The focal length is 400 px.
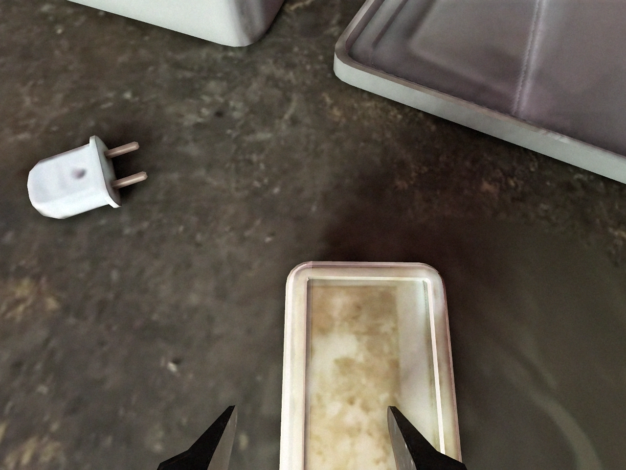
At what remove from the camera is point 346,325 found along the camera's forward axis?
0.477 feet

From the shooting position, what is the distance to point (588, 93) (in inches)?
8.50

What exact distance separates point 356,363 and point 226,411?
1.84 inches

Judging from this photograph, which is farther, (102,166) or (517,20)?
(517,20)

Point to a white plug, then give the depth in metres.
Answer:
(84,173), 0.185 metres

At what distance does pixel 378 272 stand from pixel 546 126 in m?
0.134

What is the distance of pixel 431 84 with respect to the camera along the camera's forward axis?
217mm

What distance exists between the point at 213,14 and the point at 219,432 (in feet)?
0.630

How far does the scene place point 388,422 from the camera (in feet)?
0.426

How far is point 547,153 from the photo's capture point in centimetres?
20.2

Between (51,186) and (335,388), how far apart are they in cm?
15.5

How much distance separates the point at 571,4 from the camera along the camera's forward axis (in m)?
0.236

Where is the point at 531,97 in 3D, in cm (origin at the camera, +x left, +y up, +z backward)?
(-11.7, 7.4, -21.5)

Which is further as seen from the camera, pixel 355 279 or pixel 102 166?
pixel 102 166

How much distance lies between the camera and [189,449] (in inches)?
4.02

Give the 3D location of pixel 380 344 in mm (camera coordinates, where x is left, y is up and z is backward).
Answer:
(-24, -39, -143)

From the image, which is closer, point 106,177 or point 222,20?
point 106,177

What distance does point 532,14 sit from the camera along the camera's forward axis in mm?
233
